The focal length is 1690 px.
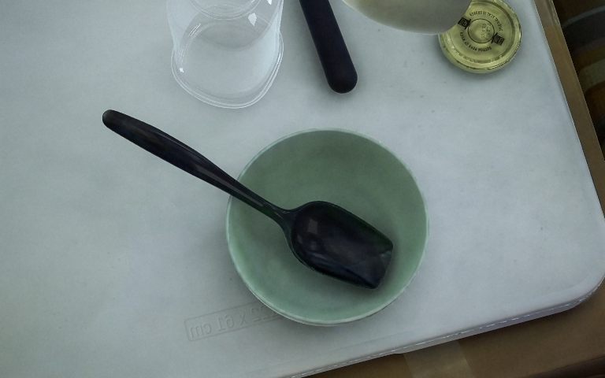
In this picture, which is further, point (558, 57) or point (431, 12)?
point (558, 57)

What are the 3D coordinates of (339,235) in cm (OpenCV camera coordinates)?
(2.8, 3.5, 128.1)

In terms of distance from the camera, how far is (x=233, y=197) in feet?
4.066

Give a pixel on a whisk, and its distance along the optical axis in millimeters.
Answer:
(343, 68), 1320 millimeters

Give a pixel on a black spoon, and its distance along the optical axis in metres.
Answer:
(361, 263), 1.280 metres

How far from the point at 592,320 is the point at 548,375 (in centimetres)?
6.5

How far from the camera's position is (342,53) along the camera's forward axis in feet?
4.344

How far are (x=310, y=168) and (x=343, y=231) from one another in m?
0.056

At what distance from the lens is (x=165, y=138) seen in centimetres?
120.0

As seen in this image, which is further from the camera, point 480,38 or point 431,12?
point 480,38

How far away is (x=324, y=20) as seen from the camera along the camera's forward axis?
1329 millimetres

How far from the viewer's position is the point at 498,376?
4.326ft

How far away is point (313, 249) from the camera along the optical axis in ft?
4.173

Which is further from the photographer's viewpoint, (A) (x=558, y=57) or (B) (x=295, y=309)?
(A) (x=558, y=57)

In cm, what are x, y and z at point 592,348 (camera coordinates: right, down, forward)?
(22.8, 12.5, 132.7)

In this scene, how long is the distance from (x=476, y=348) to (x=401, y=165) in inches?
6.82

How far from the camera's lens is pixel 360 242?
4.210 feet

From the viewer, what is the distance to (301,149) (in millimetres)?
1274

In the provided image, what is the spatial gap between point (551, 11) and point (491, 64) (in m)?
0.098
